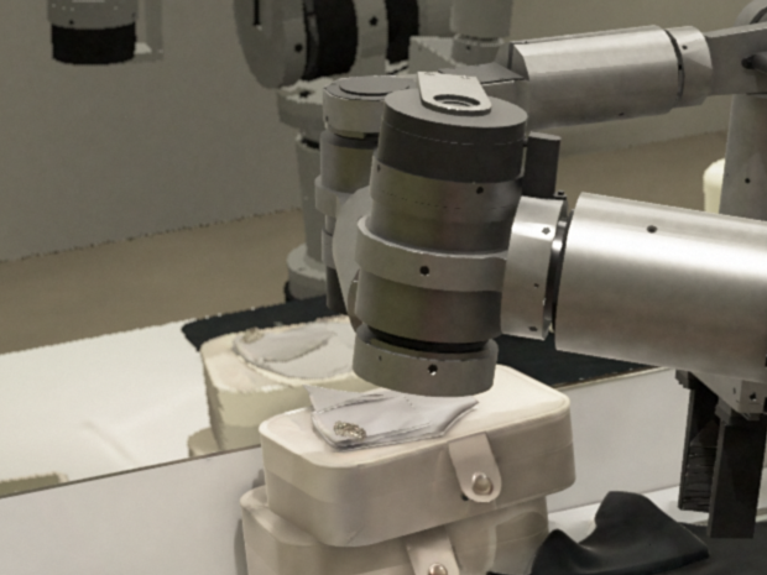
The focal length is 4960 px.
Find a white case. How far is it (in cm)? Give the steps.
Location: (485, 459)
Edges: (266, 491), (571, 424)
Apparent size = √((571 - 266)² + (491 - 424)²) = 312 px
Physical size ≈ 20.0 cm
Distance from the camera = focal length · physical size / apparent size = 4960 · 20.0 / 312 = 317.9 cm
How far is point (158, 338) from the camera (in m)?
3.188
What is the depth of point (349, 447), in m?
3.130
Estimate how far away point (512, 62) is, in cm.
287.7
